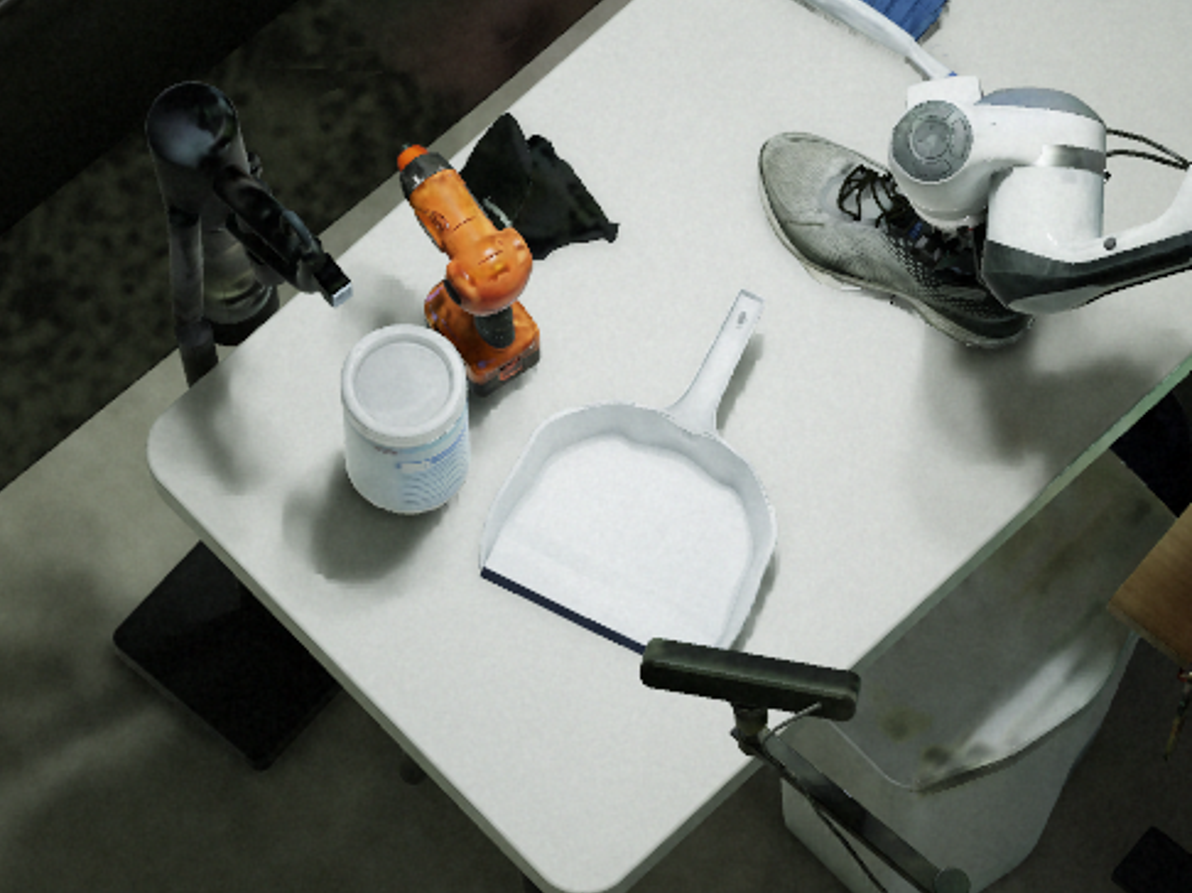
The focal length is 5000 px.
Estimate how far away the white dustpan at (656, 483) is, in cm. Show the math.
Real size ≈ 33.9 cm
Opposite edges: (586, 628), (751, 292)
Apparent size = √((751 - 586)² + (628 - 292)²) = 374 px
Depth = focal length × real size / apparent size = 5000 × 33.9 / 374 = 453.2 cm
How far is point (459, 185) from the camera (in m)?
4.352
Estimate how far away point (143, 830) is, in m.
5.325
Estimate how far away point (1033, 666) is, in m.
4.700
